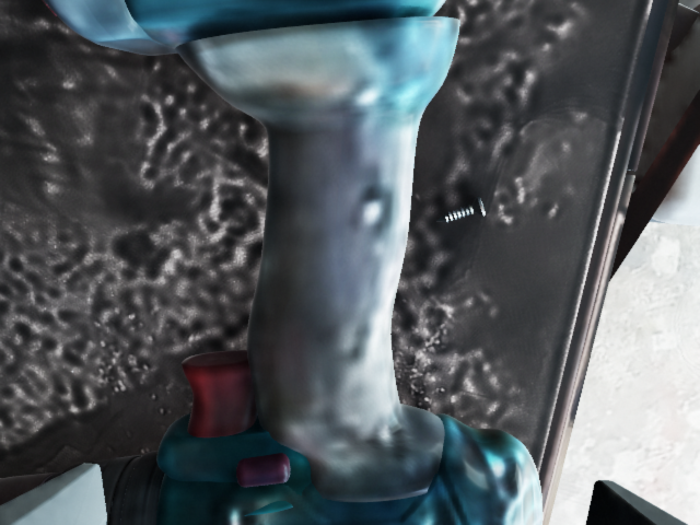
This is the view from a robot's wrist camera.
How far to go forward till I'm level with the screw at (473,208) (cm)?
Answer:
Still 10.0 cm.
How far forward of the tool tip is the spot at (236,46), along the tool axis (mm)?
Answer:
About 52 mm, forward only.
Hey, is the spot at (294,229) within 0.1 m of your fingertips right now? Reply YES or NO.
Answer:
YES
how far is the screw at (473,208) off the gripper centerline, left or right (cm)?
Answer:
About 4.0 cm to the right, I think.
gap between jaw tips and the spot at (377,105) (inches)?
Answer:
Close to 3.6 in.
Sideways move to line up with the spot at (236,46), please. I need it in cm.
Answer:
Estimate: 2.5 cm to the left.
